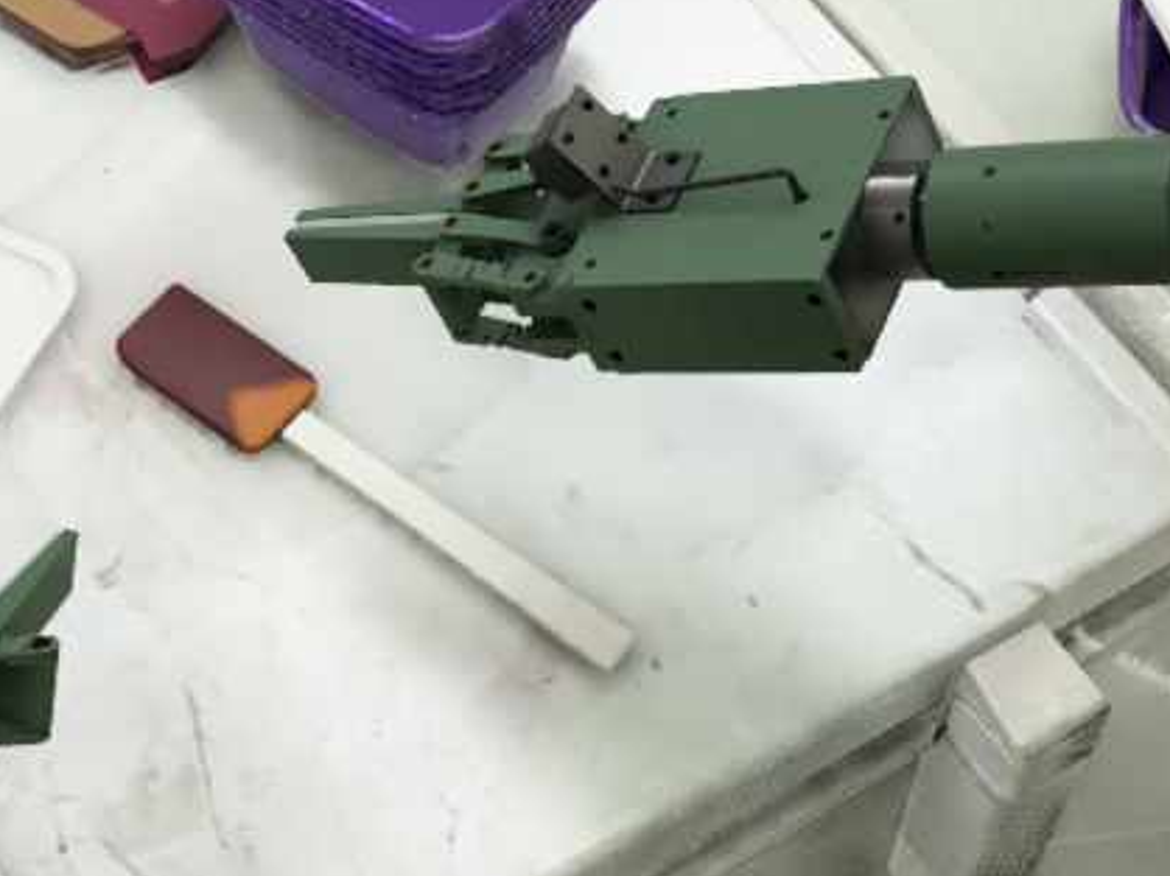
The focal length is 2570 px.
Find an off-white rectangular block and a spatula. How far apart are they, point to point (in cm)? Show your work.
Off-white rectangular block: at (1037, 743), depth ≈ 97.0 cm
Spatula: at (250, 393), depth ≈ 106.6 cm
Difference across the image ≈ 32.4 cm
Depth difference = 106.6 - 97.0 = 9.6 cm
Distance = √(difference across the image² + depth difference²) = √(32.4² + 9.6²) = 33.8 cm
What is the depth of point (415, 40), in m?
1.01
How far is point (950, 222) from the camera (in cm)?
75.2
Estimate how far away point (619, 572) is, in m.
1.01
